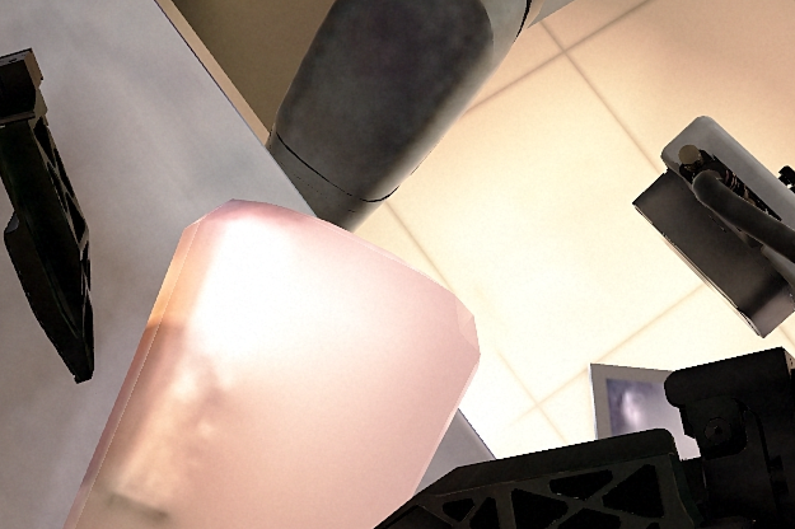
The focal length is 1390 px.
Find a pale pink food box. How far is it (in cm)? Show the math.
Pixel: (227, 415)
Edges: (132, 362), (417, 485)
Size in the image = √((417 - 132)² + (485 - 362)²) = 310 px
Physical size ≈ 9.5 cm
Distance = focal length × physical size / size in the image = 1390 × 9.5 / 310 = 42.6 cm
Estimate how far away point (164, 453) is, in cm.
40.6
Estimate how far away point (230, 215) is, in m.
0.431
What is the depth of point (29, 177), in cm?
35.5
